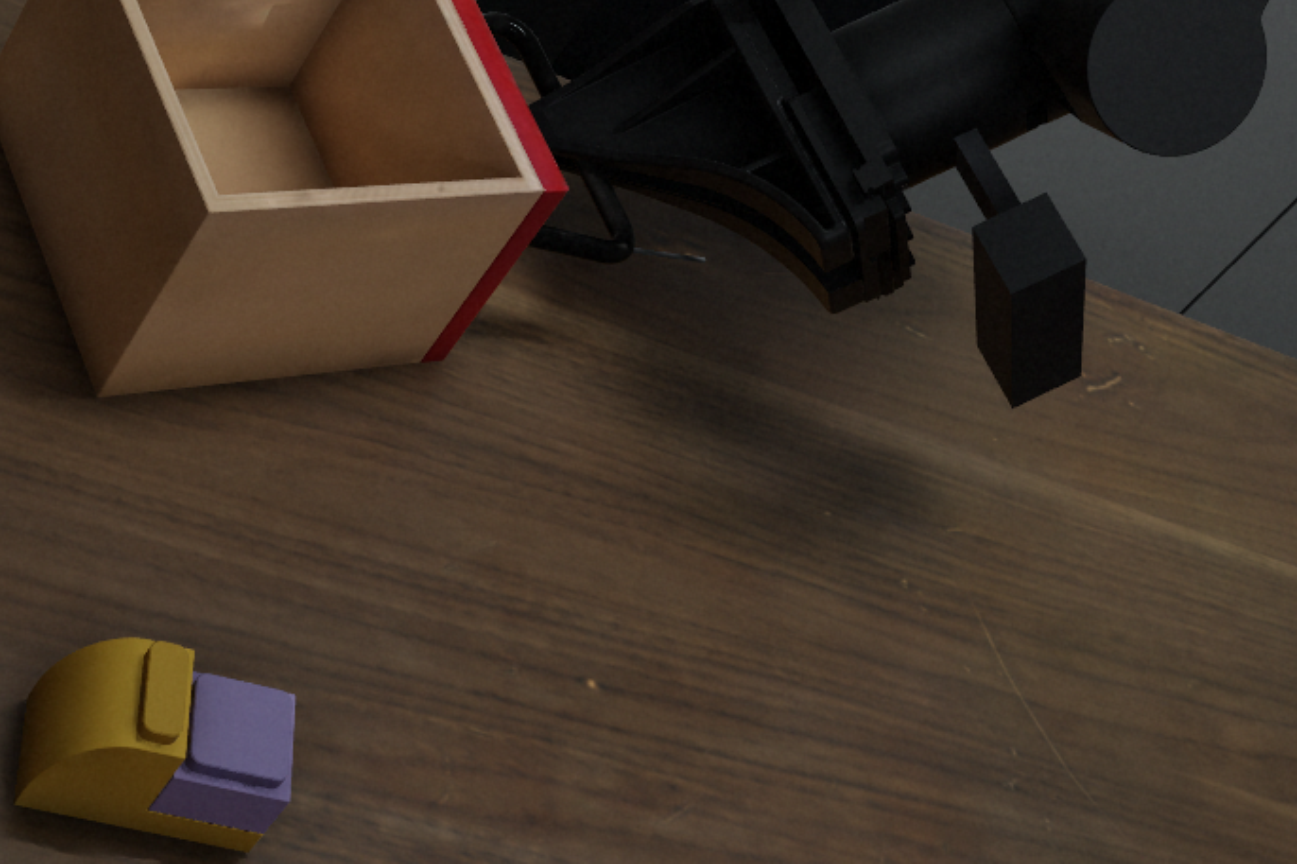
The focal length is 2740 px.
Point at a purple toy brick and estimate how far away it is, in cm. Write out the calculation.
Location: (250, 743)
Edge pixels: (215, 824), (247, 682)
Size in pixels = √((247 − 215)² + (824 − 682)²) = 146 px
Physical size ≈ 3.6 cm
Distance = focal length × physical size ÷ size in pixels = 2740 × 3.6 ÷ 146 = 67.6 cm
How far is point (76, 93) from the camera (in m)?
0.789
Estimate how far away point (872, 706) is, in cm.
85.8
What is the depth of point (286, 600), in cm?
77.5
